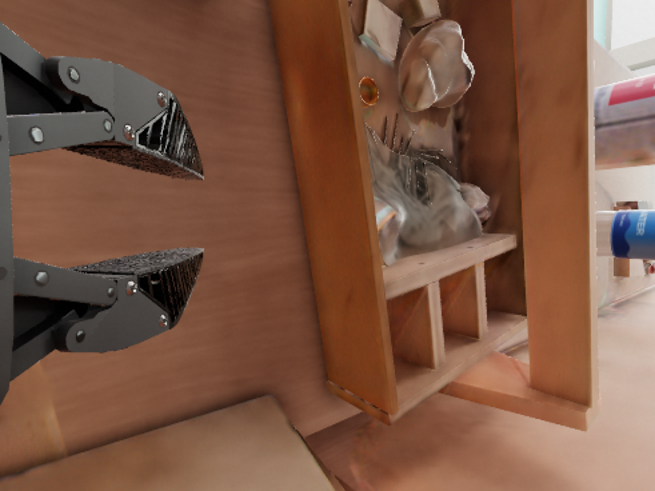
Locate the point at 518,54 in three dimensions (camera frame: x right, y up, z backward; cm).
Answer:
(14.9, 14.9, -29.5)

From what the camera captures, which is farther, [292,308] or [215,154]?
[292,308]

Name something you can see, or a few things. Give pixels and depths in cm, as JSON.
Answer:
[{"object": "small block", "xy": [418, 6], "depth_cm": 40.8}, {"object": "flat square block", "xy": [387, 32], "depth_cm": 40.3}, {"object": "water bottle", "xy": [618, 228], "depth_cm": 58.1}]

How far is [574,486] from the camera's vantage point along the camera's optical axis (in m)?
0.332

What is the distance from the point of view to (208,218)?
1.036 ft

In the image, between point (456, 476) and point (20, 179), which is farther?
point (456, 476)

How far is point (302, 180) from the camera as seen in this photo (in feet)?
1.176

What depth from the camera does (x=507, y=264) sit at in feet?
1.574

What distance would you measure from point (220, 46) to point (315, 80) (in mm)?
82

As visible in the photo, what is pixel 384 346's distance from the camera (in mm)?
312

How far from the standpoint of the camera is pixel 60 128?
0.329 ft

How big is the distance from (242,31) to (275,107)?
6.4 cm

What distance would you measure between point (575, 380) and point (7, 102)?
0.384m

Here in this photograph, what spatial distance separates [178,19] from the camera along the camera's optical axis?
0.975 feet

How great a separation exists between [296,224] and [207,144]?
0.345 feet

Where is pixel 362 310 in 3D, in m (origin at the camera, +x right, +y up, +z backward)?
(0.030, -0.055, -0.324)

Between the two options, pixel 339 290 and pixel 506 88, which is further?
pixel 506 88

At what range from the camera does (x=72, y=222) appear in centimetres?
26.1
